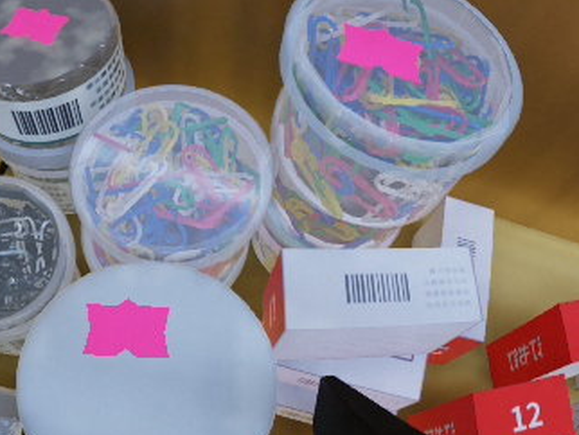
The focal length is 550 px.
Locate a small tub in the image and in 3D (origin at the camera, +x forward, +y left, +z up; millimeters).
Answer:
[58,31], at (146, 67, 55)

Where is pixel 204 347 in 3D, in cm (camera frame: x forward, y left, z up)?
(11.8, 1.8, -2.9)

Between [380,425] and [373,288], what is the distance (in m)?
0.056

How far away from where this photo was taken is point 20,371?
108mm

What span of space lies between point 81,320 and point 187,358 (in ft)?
0.082

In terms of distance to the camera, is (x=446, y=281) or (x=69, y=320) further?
(x=446, y=281)

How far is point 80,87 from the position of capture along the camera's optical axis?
14.5 centimetres

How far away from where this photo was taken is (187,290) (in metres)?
0.123

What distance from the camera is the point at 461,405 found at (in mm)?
158

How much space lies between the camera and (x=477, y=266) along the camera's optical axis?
0.624 feet

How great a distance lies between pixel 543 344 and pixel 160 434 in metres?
0.133

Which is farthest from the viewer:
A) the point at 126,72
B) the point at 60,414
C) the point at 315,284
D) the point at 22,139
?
the point at 126,72

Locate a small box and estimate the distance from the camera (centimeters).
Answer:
(331, 319), 13.0 centimeters

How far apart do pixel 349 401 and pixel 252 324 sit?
0.036m

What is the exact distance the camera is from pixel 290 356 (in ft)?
0.509

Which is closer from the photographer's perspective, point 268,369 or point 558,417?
point 268,369

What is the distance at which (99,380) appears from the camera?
0.111 metres

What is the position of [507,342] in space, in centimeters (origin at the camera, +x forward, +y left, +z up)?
(19.9, -8.4, -4.8)

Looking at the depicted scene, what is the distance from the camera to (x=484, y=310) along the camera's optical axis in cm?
18.3
